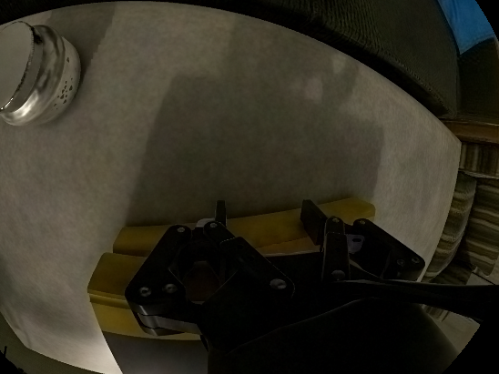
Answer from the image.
Please check if the fingers are aligned to point (x=291, y=126) within 3 cm. Answer yes or no.
no
how far point (x=342, y=201) from gripper fingers
Give it in centimetres. Round it. Just the number.
10
So how far away from us is point (x=398, y=194) in this picture? Give it in centimetres. Round it. Just the number.
24
Which way must you shift to be aligned with point (x=398, y=194): left or right?
right
